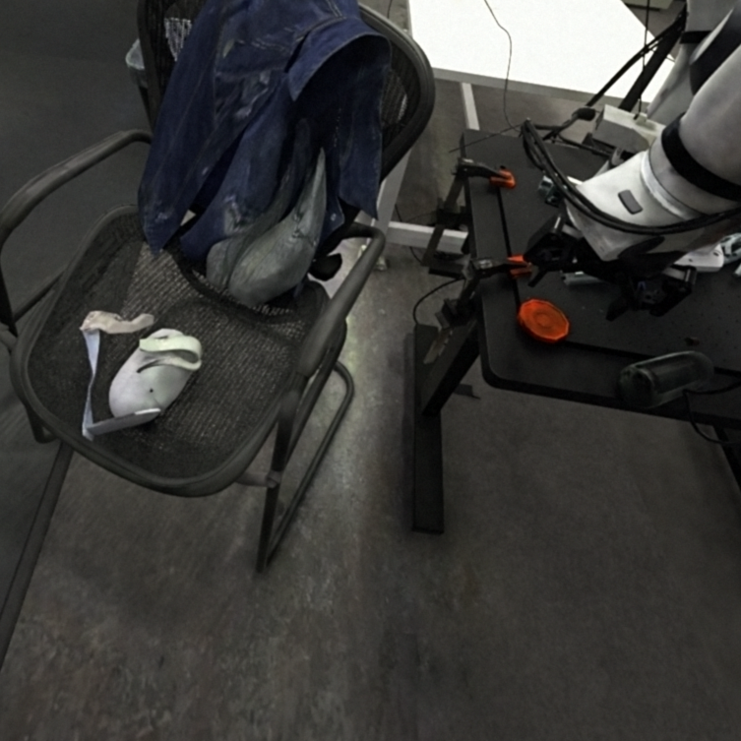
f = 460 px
1. Please work out how wide the dark rounded cylinder is. Give it in centimetres.
5.1 cm
2. Which of these is closer to the viewer: the dark grey office chair at [56, 408] or the dark rounded cylinder?
the dark rounded cylinder
3. What's the depth of the orange disc in this frame? Give it in centimetres.
58.6 cm
4. Figure out the length of the dark rounded cylinder. Give it in centimetres.
11.4 cm
